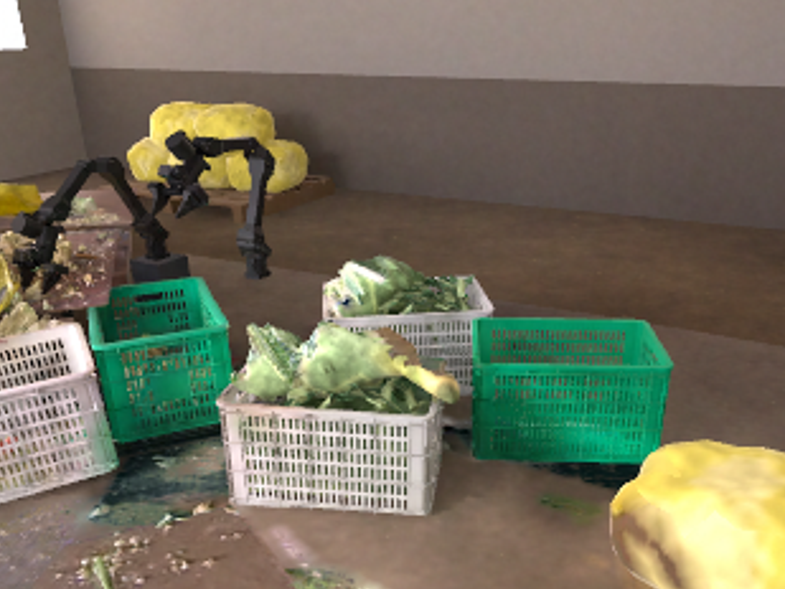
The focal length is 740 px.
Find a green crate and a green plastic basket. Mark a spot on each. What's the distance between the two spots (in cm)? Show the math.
Green crate: at (641, 371), depth ≈ 193.5 cm
Green plastic basket: at (168, 389), depth ≈ 206.5 cm
Gap across the image ≈ 128.5 cm
Depth gap = 206.5 - 193.5 = 13.0 cm
Straight-line distance = sqrt(gap across the image^2 + depth gap^2) = sqrt(128.5^2 + 13.0^2) = 129.2 cm
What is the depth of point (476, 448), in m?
2.06
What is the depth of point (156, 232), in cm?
256.2
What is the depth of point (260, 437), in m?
1.78
